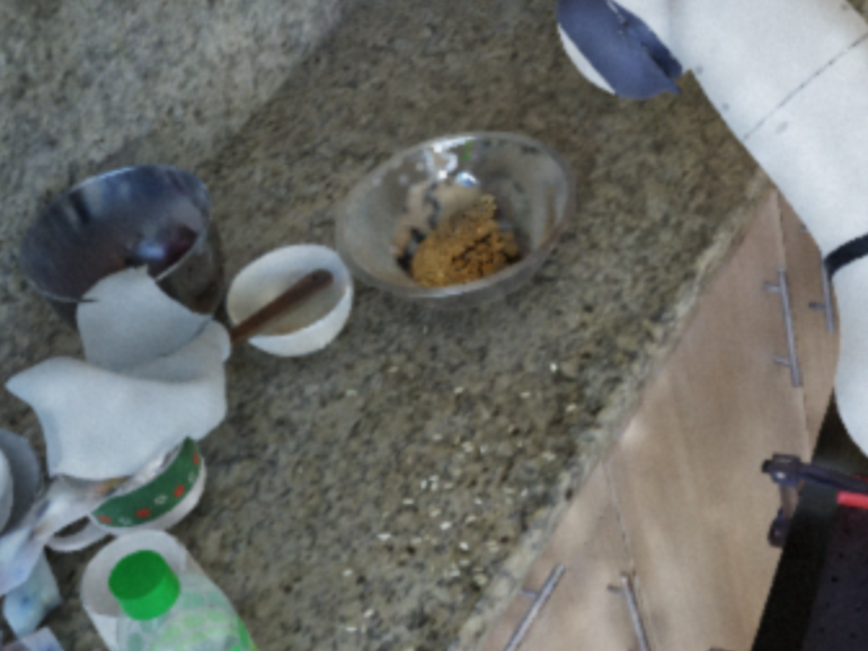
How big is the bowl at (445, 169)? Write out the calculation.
Physical span ~ 24.1 cm
Edges: (336, 220), (570, 220)
Apparent span = 570 - 336 = 234 px
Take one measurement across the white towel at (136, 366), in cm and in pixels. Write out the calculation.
Physical span ~ 19.1 cm
Edges: (38, 419), (218, 323)
Apparent span = sqrt((218 - 38)**2 + (419 - 323)**2) = 204 px
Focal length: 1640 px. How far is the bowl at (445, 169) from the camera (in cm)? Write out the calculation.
Distance from the camera = focal length * physical span / apparent span = 1640 * 24.1 / 234 = 168.9 cm
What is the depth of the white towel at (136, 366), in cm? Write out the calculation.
Distance from the camera = focal length * physical span / apparent span = 1640 * 19.1 / 204 = 153.5 cm
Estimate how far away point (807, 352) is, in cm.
205.5
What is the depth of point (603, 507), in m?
1.615
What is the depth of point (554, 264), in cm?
165.2
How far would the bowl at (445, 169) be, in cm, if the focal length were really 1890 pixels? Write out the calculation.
Distance from the camera = focal length * physical span / apparent span = 1890 * 24.1 / 234 = 194.7 cm
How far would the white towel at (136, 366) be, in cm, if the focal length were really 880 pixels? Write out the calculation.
Distance from the camera = focal length * physical span / apparent span = 880 * 19.1 / 204 = 82.4 cm
